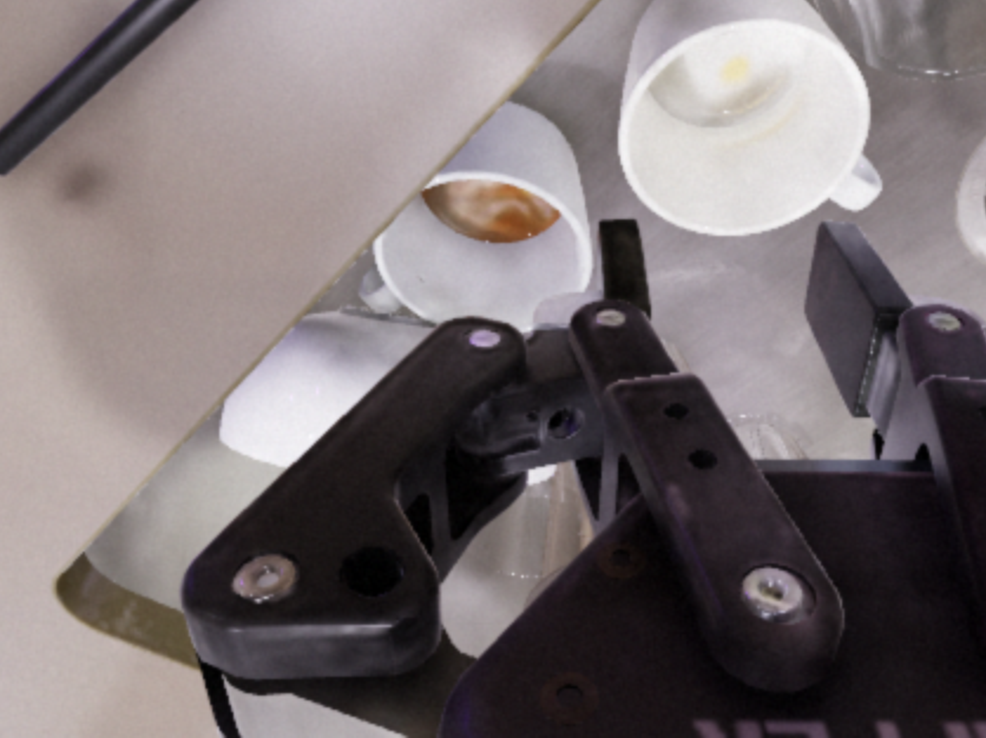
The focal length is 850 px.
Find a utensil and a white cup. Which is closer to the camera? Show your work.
Utensil: pixel (126, 45), depth: about 16.2 cm
White cup: pixel (708, 123), depth: about 37.4 cm
Depths: 16.2 < 37.4
Closer: utensil
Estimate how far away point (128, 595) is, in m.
0.356
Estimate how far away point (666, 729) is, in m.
0.071
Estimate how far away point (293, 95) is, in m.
0.175
